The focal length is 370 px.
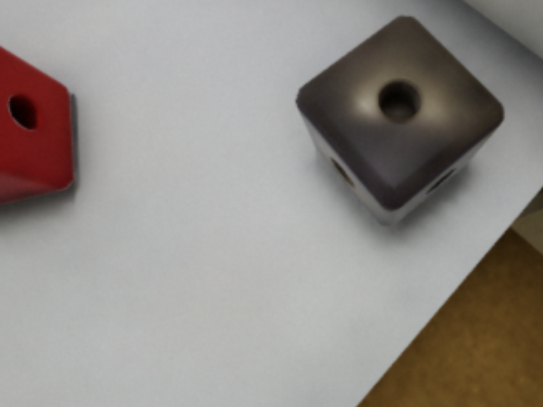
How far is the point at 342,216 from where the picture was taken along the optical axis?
0.11 meters

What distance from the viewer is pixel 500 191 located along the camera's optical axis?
0.10 meters

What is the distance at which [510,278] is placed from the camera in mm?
176

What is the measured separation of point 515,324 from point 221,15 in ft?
0.64

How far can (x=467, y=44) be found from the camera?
107 mm

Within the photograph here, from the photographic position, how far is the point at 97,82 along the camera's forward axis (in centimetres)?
13.8

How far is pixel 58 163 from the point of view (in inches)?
4.90

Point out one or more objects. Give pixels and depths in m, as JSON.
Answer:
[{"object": "dark block", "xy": [425, 122], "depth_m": 0.072}]

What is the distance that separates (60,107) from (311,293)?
93mm

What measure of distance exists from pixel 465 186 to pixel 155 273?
92mm

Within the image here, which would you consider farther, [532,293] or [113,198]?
[532,293]

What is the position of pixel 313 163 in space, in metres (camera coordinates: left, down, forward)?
(-0.014, -0.012, 0.113)

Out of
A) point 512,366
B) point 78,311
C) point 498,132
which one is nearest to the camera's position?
point 498,132

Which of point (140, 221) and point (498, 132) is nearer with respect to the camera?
point (498, 132)

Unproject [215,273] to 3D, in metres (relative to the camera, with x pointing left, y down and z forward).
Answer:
(0.014, 0.019, 0.115)

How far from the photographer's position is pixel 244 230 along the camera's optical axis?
0.376 ft

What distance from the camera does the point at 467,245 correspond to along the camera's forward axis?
9.6 cm

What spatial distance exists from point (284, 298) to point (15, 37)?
12.7 centimetres
